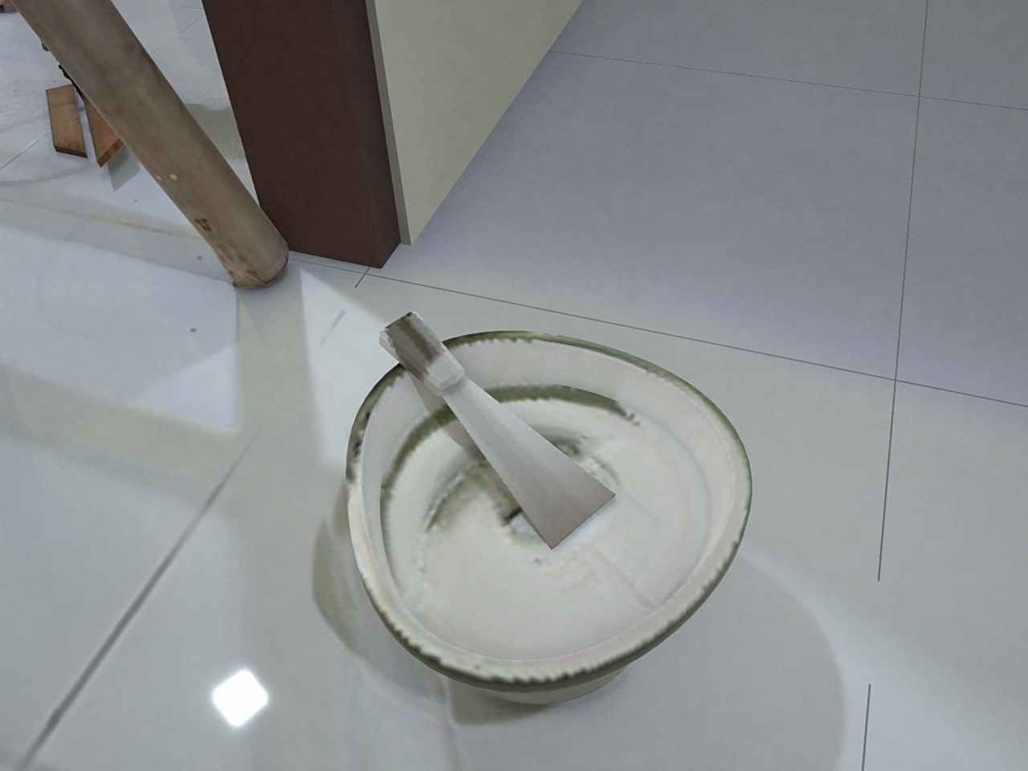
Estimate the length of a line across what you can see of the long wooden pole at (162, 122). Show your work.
Physical span ≈ 5.8 cm
Endpoints: (129, 150), (185, 105)
Apparent span = √((185 − 129)² + (150 − 105)²) = 72 px
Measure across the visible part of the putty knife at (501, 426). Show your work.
Physical span ≈ 17.9 cm
Endpoints: (407, 314), (583, 522)
Apparent span = √((583 − 407)² + (522 − 314)²) = 272 px
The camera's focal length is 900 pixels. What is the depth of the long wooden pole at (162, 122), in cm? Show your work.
Depth = focal length × physical span ÷ apparent span = 900 × 5.8 ÷ 72 = 72.5 cm
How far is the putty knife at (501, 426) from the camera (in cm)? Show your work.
Depth = focal length × physical span ÷ apparent span = 900 × 17.9 ÷ 272 = 59.2 cm
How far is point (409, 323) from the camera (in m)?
0.59
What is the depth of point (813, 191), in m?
0.96
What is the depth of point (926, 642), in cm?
59.8
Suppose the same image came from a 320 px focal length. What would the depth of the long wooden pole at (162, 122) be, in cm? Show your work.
Depth = focal length × physical span ÷ apparent span = 320 × 5.8 ÷ 72 = 25.8 cm
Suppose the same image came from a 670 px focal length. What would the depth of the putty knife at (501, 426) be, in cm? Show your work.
Depth = focal length × physical span ÷ apparent span = 670 × 17.9 ÷ 272 = 44.1 cm
